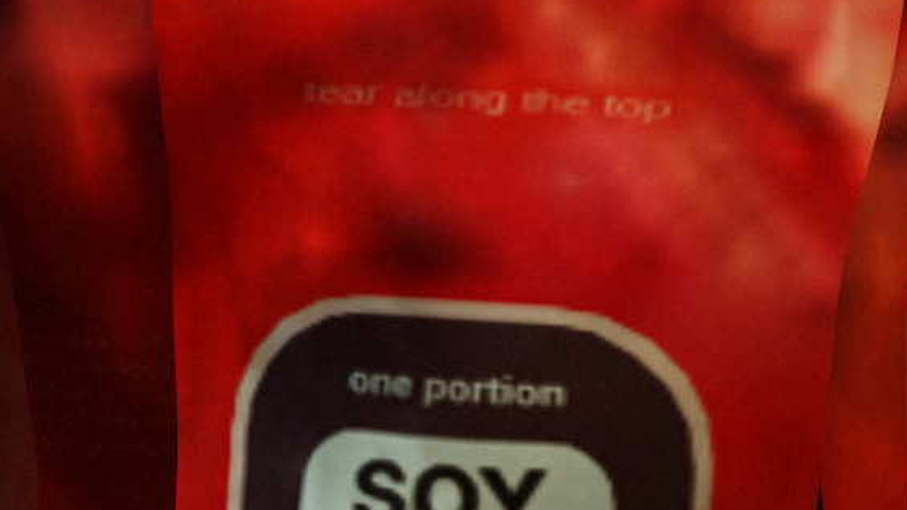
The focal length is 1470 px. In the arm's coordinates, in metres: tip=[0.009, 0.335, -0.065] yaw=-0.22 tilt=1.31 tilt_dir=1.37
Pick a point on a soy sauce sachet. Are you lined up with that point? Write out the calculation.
Soy sauce sachet: at (434, 242)
Where the gripper would land, going straight down: (483, 437)
Offset right in the image ≈ -0.003 m
Offset up in the image ≈ 0.007 m
Image right, in the arm's axes = (cos(yaw), sin(yaw)) = (cos(-0.22), sin(-0.22)) = (0.976, -0.218)
Image up, in the arm's axes = (-sin(yaw), cos(yaw)) = (0.218, 0.976)
Move = offset right × image right + offset up × image up = -0.003 × (0.976, -0.218) + 0.007 × (0.218, 0.976) = (-0.001, 0.007) m
Target = tip + move = (0.009, 0.335) + (-0.001, 0.007) = (0.008, 0.342) m
Distance to move = √((-0.001)² + 0.007²) = 0.007 m
Lined up (within 0.02 m)? 0.007 < 0.02, so yes
